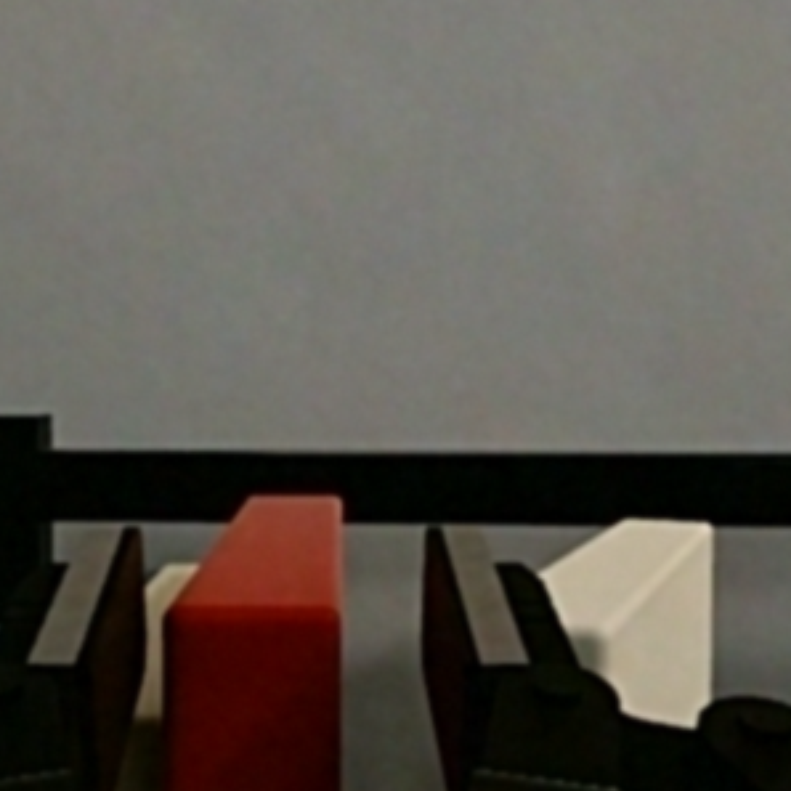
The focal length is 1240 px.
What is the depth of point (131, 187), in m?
0.389
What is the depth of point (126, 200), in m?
0.389
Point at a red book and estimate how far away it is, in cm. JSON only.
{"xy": [250, 757], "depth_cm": 15.7}
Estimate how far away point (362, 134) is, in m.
0.383
